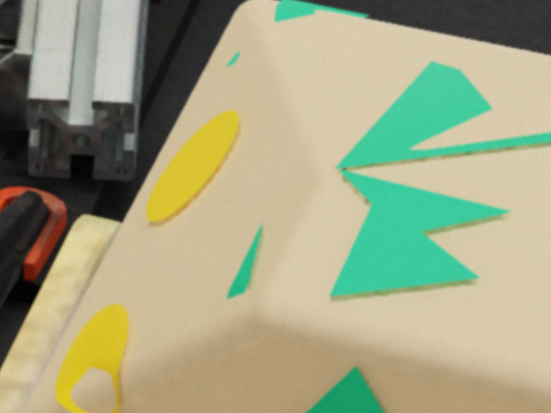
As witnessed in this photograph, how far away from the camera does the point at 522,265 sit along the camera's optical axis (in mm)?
1265

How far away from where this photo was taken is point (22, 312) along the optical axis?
6.340 ft

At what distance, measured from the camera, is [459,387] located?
4.083 feet

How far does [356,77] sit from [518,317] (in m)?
0.121

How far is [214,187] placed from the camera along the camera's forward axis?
1335 millimetres

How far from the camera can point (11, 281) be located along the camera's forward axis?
191.5 cm

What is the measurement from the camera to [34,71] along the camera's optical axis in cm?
195.2

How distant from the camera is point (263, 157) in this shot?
1.325 meters

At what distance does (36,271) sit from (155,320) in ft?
2.078

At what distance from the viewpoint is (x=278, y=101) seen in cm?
134.8

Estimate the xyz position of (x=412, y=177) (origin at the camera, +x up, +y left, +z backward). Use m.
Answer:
(0.007, -0.034, -1.286)

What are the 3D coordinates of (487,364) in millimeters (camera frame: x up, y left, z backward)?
(-37, -50, -1242)

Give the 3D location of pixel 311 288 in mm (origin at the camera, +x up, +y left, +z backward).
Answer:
(-20, -9, -1257)

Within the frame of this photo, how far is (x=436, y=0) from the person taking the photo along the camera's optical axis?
2.064 meters

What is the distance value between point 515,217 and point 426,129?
0.040m
